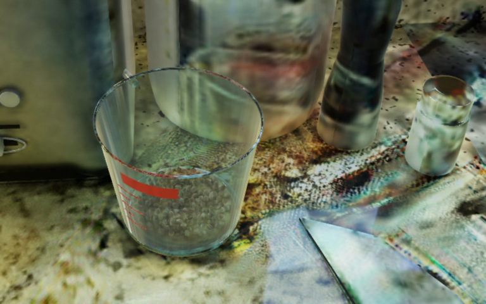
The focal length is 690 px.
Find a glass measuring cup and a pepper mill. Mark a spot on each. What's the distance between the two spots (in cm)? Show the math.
Glass measuring cup: at (204, 142), depth ≈ 56.5 cm
Pepper mill: at (344, 83), depth ≈ 57.7 cm
Gap across the image ≈ 12.7 cm
Depth gap = 57.7 - 56.5 = 1.2 cm
Distance = √(gap across the image² + depth gap²) = √(12.7² + 1.2²) = 12.8 cm
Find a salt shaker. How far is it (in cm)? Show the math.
Location: (430, 130)
Edge pixels: (427, 174), (452, 76)
Apparent size = √((452 - 427)² + (174 - 76)²) = 101 px
Physical size ≈ 8.7 cm
Depth = focal length · physical size / apparent size = 690 · 8.7 / 101 = 59.4 cm
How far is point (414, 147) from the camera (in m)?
0.591
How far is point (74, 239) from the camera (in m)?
0.527
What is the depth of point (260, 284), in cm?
50.4
